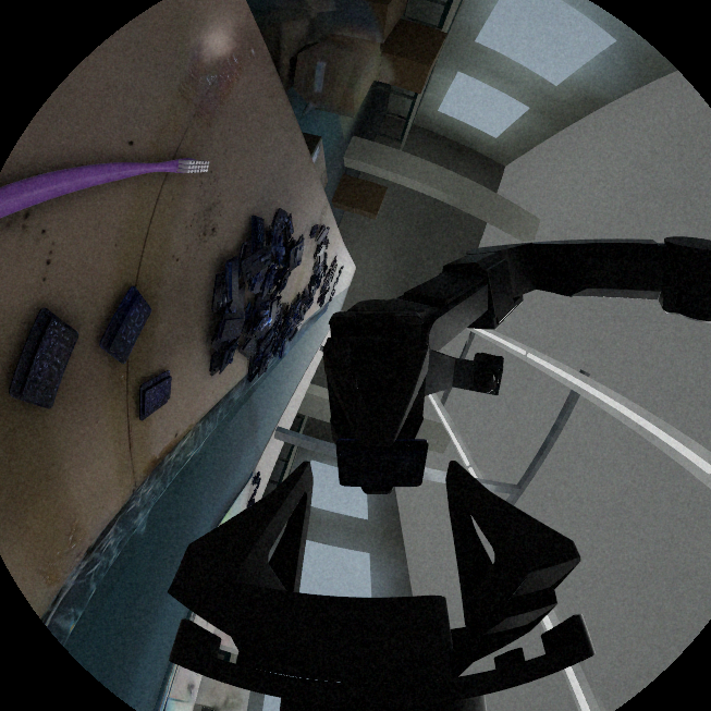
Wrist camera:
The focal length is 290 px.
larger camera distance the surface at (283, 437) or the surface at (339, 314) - The surface at (283, 437)
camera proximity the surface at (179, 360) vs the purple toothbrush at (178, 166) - The purple toothbrush at (178, 166)
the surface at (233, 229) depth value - 26 centimeters
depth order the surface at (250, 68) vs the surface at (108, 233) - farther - The surface at (250, 68)
